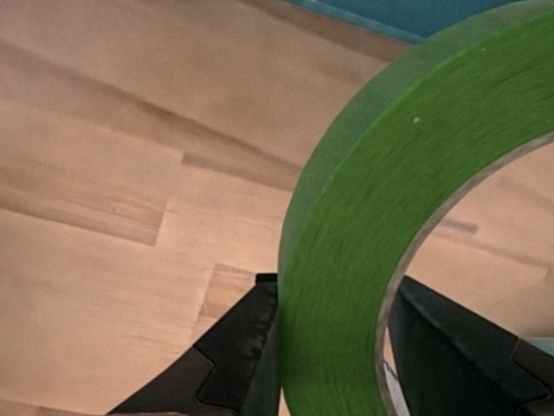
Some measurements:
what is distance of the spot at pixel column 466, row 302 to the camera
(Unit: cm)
28.2cm.

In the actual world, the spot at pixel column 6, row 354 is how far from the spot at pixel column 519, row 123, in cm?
24.4cm.

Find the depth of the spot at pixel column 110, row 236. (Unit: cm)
23.5cm.

